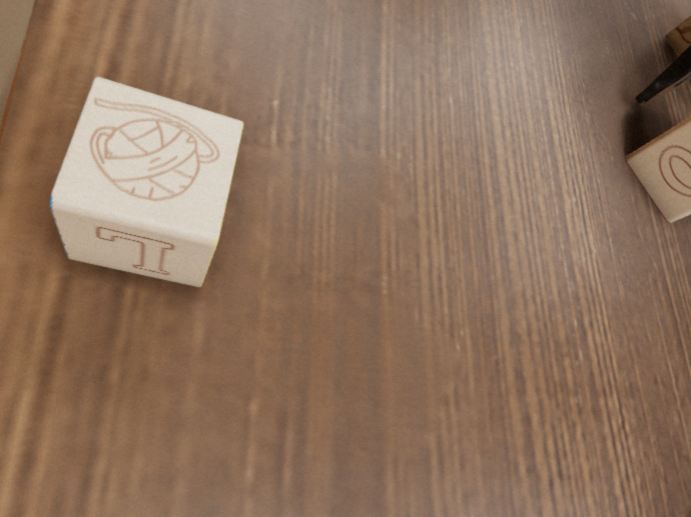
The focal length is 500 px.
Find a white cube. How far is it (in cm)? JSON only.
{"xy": [161, 178], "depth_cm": 9.5}
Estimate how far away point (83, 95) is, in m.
0.128
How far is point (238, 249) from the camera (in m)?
0.128
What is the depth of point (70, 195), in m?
0.089
